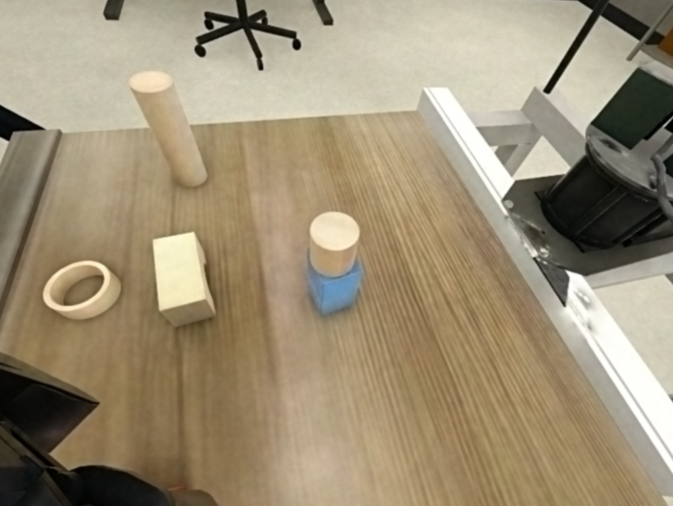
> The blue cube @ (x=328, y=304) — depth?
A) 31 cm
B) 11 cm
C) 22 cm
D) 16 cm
C
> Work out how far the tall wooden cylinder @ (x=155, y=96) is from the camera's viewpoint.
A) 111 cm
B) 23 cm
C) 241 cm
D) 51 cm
B
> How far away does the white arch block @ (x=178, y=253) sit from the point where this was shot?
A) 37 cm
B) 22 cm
B
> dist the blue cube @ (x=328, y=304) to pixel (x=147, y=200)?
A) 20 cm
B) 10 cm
A
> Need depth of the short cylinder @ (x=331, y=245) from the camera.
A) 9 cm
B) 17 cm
B
